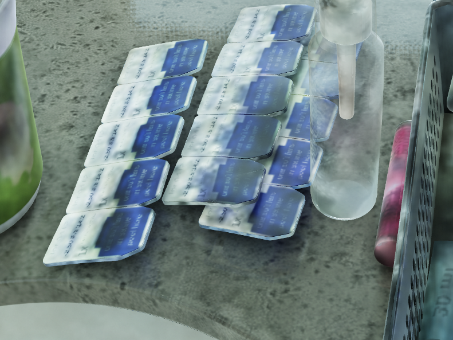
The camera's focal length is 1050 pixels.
From the image, the width of the small clear bottle at pixel (354, 143) is estimated at 0.03 m.
Looking through the camera, the small clear bottle at pixel (354, 143) is about 0.42 m away.
